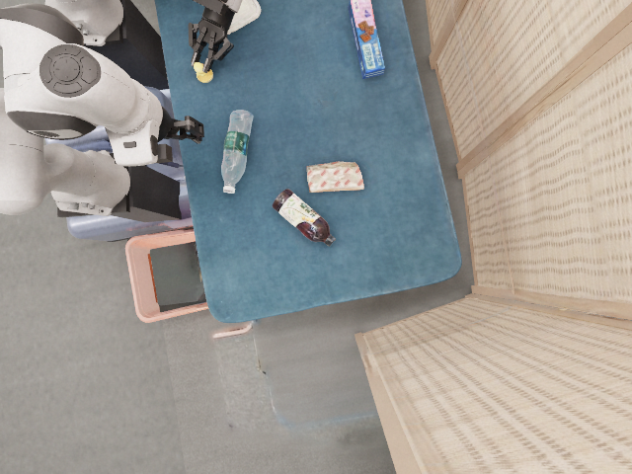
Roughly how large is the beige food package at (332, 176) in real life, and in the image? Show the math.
Actual span ≈ 14.7 cm
Edge pixels: (307, 178), (361, 175)
Apparent span = √((361 - 307)² + (178 - 175)²) = 54 px
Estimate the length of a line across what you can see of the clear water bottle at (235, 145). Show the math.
Actual span ≈ 20.9 cm
Edge pixels: (229, 186), (241, 109)
Apparent span = √((241 - 229)² + (186 - 109)²) = 78 px
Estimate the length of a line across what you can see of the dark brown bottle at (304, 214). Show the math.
Actual span ≈ 6.5 cm
Edge pixels: (294, 225), (311, 207)
Apparent span = √((311 - 294)² + (225 - 207)²) = 25 px
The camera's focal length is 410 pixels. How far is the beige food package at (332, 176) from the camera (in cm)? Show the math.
Depth = focal length × actual span / apparent span = 410 × 14.7 / 54 = 111.6 cm
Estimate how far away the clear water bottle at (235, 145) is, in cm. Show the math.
Depth = focal length × actual span / apparent span = 410 × 20.9 / 78 = 109.9 cm
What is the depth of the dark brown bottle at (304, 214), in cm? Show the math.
Depth = focal length × actual span / apparent span = 410 × 6.5 / 25 = 106.6 cm
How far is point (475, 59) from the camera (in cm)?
141.8
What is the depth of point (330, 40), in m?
1.165
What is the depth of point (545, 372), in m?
0.743
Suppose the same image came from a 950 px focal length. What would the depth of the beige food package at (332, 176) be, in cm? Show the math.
Depth = focal length × actual span / apparent span = 950 × 14.7 / 54 = 258.6 cm
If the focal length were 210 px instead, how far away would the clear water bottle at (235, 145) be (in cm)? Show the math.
Depth = focal length × actual span / apparent span = 210 × 20.9 / 78 = 56.3 cm
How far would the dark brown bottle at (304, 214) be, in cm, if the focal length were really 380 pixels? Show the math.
Depth = focal length × actual span / apparent span = 380 × 6.5 / 25 = 98.8 cm
